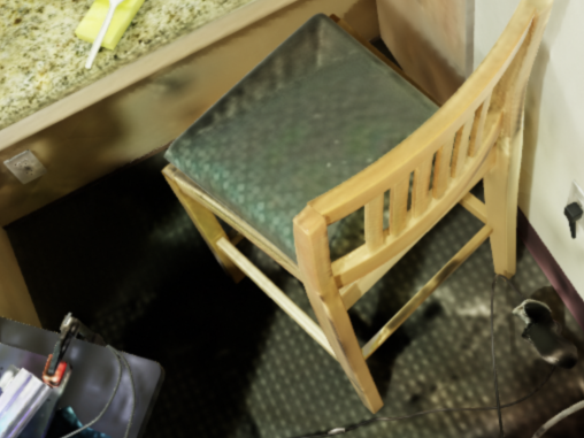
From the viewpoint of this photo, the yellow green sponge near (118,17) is 1.45 m away.
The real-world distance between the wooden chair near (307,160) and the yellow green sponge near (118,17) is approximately 0.43 m.
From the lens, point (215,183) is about 1.73 m away.
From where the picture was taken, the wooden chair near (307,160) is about 1.69 m away.
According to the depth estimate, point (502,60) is 1.25 m from the camera.
